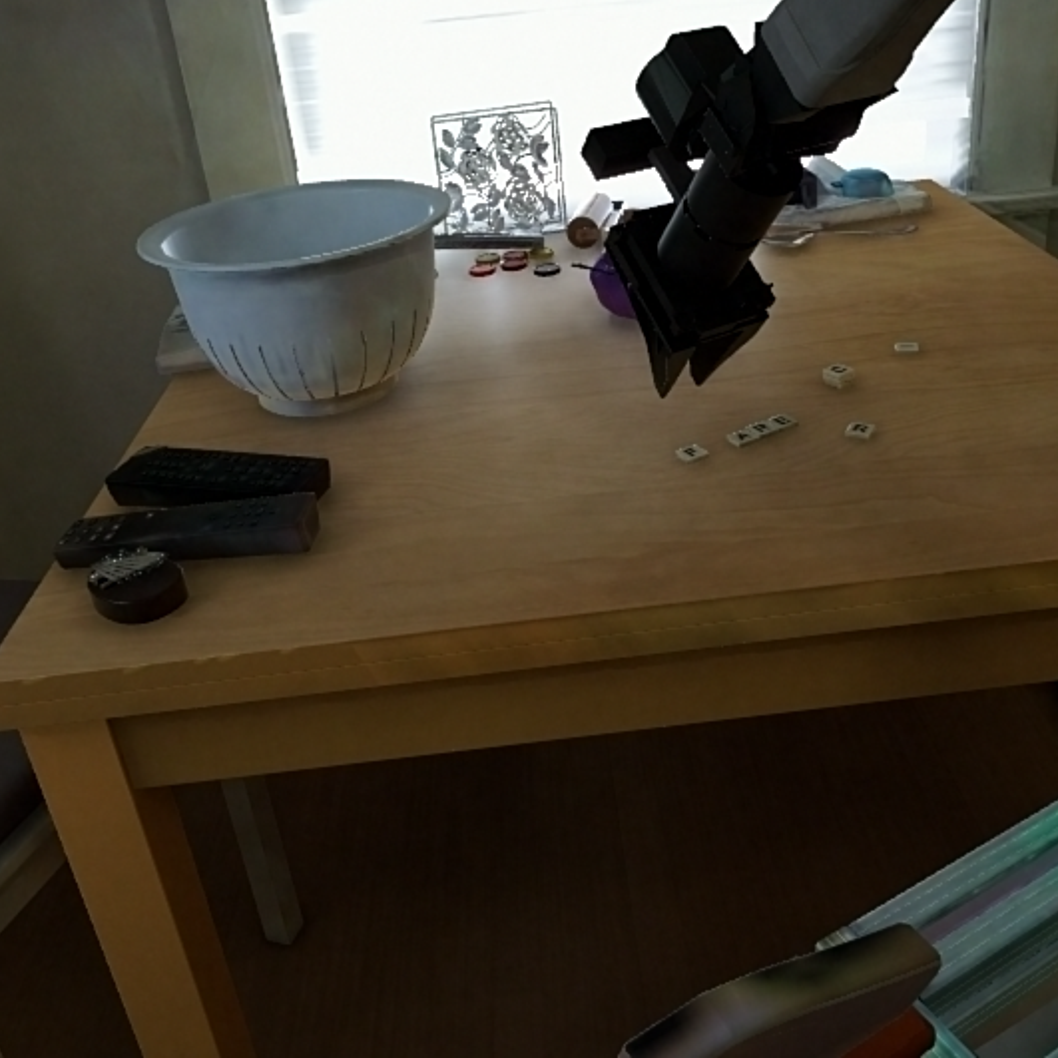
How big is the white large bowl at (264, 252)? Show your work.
Real size ≈ 20.5 cm
Opposite edges: (179, 297), (434, 297)
Apparent size = 434 − 179 = 255 px
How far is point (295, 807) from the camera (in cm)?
158.8
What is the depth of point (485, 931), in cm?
136.9
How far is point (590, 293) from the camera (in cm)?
119.7
